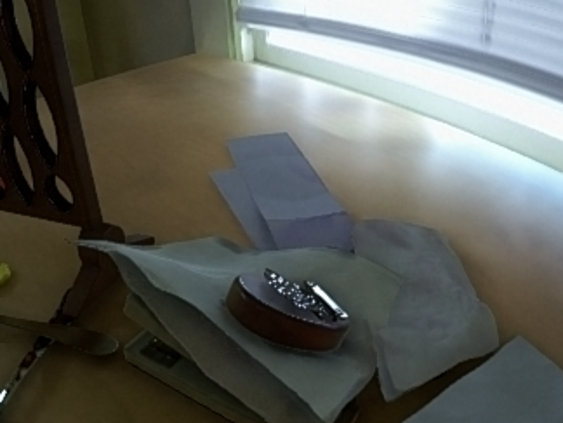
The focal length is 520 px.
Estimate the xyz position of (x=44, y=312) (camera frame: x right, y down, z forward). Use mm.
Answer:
(-170, 71, 337)

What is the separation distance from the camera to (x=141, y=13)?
1193 millimetres

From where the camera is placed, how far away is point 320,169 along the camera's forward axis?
52.4 centimetres

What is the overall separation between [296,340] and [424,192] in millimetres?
287

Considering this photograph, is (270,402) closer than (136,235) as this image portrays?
Yes

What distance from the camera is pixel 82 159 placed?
318mm

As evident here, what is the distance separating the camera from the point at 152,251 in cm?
33.0

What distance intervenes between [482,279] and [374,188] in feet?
0.494

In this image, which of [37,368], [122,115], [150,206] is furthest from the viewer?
[122,115]

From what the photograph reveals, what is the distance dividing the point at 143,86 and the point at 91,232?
518 mm

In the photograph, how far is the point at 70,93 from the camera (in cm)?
29.6

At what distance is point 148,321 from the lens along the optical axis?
0.864 feet

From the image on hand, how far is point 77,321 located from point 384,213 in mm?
272

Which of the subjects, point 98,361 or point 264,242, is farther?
point 264,242

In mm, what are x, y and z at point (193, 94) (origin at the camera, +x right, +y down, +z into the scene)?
(-125, -174, 745)

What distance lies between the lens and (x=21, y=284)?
0.364 meters

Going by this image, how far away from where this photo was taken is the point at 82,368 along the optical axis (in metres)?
0.293
